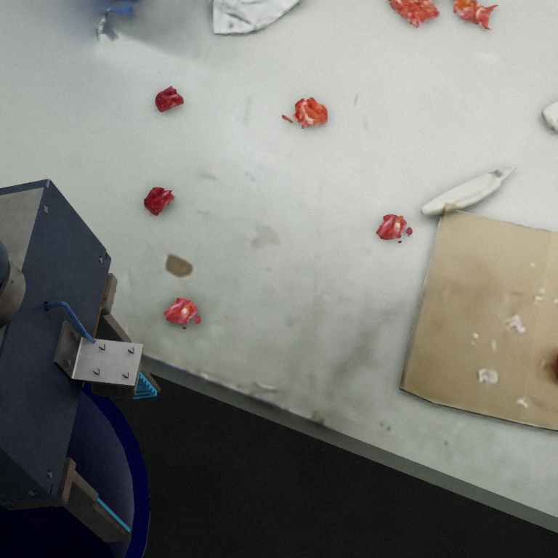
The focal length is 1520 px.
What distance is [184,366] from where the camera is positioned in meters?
1.06

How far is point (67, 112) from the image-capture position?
3.743ft

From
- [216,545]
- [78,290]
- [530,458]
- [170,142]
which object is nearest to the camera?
[78,290]

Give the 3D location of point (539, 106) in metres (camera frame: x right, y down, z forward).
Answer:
(0.198, -0.131, 1.156)

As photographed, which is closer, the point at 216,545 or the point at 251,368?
the point at 251,368

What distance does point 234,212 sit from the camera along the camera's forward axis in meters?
1.11

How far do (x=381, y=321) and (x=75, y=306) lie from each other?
0.997ft

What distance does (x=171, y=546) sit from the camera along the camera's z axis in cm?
181.9

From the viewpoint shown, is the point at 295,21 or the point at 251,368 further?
the point at 295,21

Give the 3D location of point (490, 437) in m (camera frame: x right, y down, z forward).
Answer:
(0.146, 0.109, 1.043)

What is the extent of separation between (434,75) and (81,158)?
0.28m

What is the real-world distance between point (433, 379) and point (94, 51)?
365 mm

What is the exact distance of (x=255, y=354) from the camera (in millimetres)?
1064

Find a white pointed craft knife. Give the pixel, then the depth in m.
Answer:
[490, 184], 1.117 m

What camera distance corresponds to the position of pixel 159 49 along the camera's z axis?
3.830 ft

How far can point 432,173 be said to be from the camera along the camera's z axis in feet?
3.70

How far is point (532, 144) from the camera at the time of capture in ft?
3.75

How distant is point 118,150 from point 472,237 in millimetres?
269
